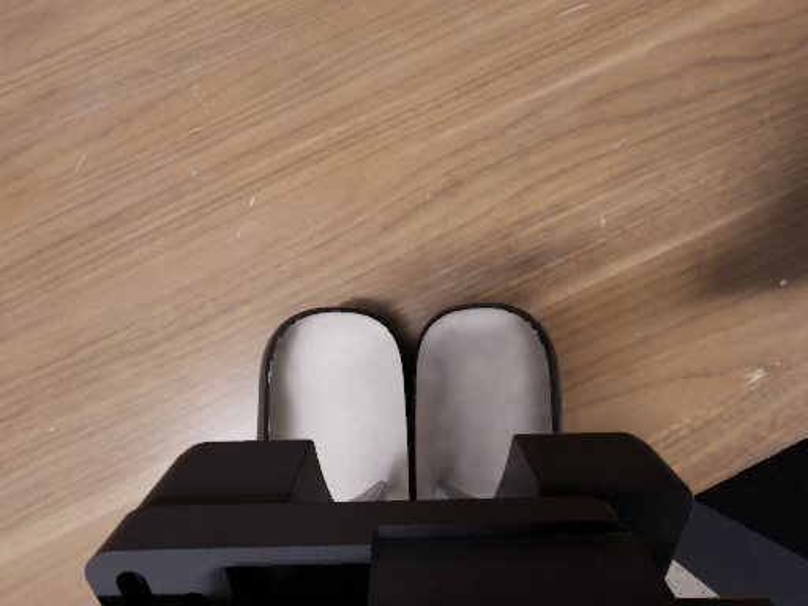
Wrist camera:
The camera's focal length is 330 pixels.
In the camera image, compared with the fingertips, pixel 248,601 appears lower.
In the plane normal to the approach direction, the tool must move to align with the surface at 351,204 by 0.031 m left and 0.117 m up.
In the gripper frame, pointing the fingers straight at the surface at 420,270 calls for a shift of 0.006 m right and 0.085 m up.
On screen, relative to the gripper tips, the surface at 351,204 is higher.
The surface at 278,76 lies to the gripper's left.
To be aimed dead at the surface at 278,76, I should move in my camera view up.
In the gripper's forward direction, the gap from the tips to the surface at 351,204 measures 0.075 m.
